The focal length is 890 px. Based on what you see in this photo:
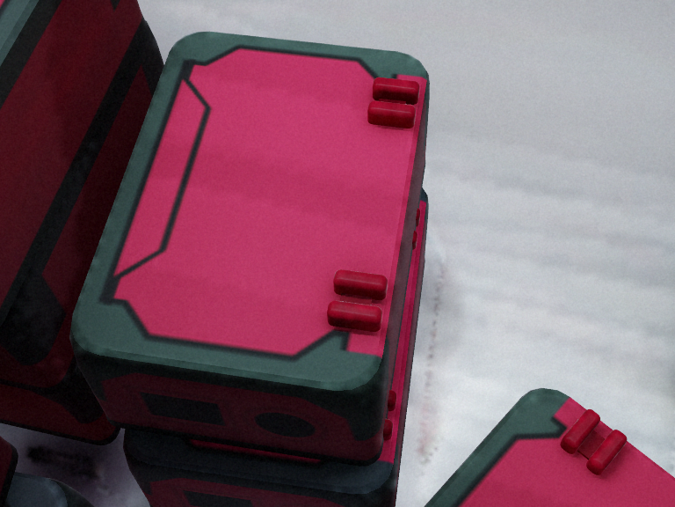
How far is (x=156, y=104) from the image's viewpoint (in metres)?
0.232

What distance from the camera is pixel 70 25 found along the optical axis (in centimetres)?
20.5

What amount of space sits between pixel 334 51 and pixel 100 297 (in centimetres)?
9.2

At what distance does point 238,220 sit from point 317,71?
1.99 inches

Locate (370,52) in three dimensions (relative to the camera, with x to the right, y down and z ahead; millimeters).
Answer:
(9, -54, 239)

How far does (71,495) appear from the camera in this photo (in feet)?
0.742

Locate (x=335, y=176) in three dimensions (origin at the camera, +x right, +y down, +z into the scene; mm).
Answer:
(-1, -19, 218)

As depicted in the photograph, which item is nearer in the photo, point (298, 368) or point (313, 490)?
point (298, 368)

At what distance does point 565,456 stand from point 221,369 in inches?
3.65

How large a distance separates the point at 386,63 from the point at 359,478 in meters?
0.108

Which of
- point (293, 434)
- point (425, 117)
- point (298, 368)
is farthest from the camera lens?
point (425, 117)

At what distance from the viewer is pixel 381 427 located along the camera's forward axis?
8.40 inches

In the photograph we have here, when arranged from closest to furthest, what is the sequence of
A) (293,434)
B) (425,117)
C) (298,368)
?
(298,368), (293,434), (425,117)

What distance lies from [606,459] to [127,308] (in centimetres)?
12.1

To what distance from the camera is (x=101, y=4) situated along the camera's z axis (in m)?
0.218

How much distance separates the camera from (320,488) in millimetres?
223

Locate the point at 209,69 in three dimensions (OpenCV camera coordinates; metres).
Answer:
(-0.034, -0.049, 0.238)

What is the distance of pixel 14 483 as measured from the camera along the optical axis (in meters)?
0.225

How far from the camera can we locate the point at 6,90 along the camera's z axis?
18.4 centimetres

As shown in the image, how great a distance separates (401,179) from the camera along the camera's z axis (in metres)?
0.217

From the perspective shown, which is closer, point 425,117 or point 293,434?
point 293,434

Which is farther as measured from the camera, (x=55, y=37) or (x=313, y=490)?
(x=313, y=490)
